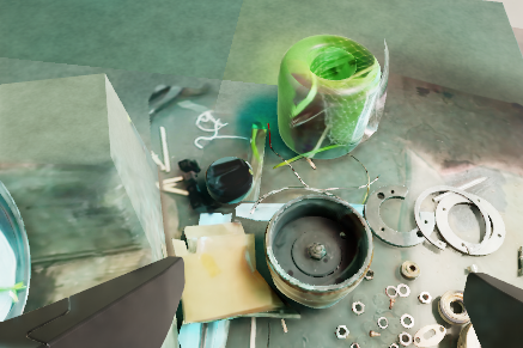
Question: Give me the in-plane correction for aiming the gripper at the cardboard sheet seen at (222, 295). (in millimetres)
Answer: Left by 80 millimetres, down by 122 millimetres.

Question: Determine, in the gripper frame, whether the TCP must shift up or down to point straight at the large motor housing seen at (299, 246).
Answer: Down.

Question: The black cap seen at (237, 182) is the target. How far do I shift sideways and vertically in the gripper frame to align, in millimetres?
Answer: Left by 80 millimetres, down by 44 millimetres.

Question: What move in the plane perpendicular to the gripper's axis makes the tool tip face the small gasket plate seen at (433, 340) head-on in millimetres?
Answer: Right by 120 millimetres, down by 178 millimetres.

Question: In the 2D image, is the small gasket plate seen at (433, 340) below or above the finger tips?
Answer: Below.

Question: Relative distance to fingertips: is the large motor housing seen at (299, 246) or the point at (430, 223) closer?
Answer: The large motor housing seen at (299, 246).

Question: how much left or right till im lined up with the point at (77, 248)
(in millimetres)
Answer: Left by 191 millimetres.

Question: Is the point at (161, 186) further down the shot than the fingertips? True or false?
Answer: False.

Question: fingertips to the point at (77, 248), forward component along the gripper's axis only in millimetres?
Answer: Approx. 168 millimetres.

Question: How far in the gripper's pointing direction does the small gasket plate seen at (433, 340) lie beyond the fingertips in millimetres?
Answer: Approx. 189 millimetres.

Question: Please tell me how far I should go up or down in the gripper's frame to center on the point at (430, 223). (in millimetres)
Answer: Down by 92 millimetres.

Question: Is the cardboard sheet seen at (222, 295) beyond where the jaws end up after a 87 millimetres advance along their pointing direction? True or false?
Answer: True.

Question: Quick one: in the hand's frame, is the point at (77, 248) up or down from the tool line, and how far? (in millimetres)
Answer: Down by 68 millimetres.

